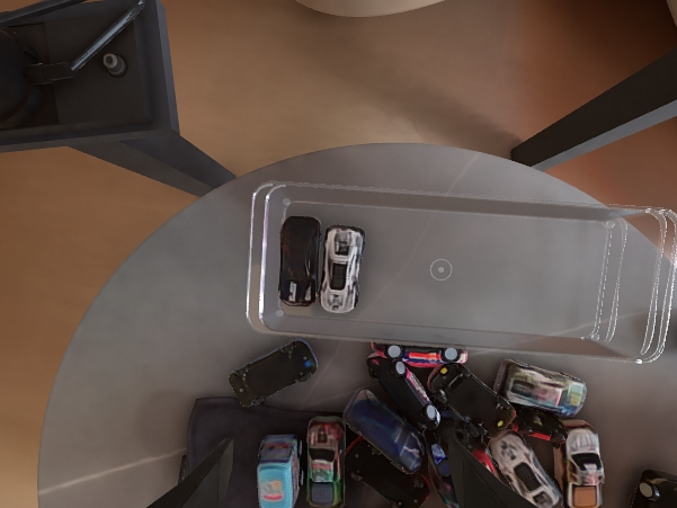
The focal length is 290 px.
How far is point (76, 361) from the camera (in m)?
0.238
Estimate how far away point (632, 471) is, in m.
0.235
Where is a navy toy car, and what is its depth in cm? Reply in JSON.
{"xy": [381, 421], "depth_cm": 20.9}
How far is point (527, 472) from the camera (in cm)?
21.7
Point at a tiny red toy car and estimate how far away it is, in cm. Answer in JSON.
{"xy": [526, 419], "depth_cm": 21.9}
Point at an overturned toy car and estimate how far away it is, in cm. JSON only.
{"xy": [480, 412], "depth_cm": 21.5}
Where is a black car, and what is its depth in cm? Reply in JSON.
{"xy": [292, 290], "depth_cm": 21.5}
